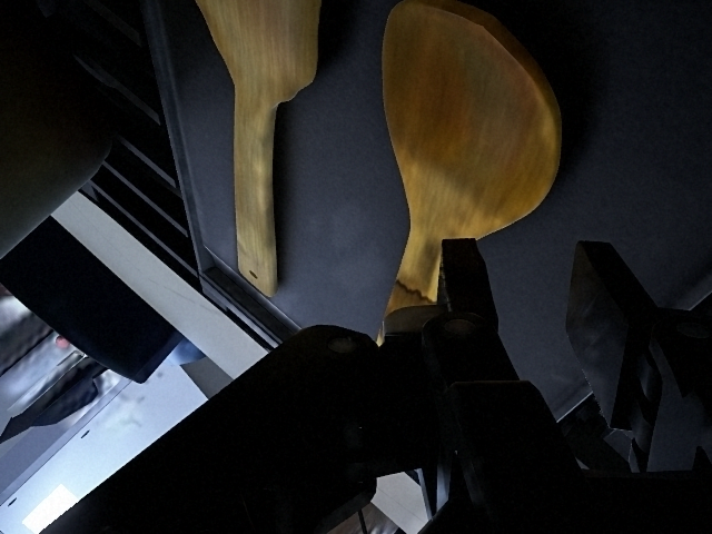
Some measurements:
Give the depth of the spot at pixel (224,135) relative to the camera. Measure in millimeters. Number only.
367
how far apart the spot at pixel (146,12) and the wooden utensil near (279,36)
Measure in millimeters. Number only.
98
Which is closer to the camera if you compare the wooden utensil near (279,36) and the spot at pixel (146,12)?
wooden utensil near (279,36)
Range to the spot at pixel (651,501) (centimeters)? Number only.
9.2
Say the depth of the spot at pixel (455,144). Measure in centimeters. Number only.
23.9
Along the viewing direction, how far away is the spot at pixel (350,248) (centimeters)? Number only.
35.7
